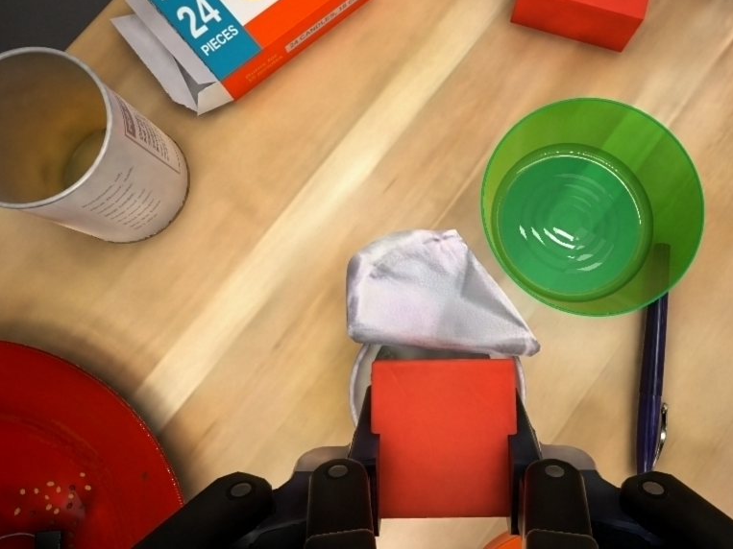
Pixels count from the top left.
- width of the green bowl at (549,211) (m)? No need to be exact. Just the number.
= 0.12
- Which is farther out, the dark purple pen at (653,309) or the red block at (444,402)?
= dark purple pen
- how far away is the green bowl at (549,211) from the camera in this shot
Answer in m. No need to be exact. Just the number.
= 0.34
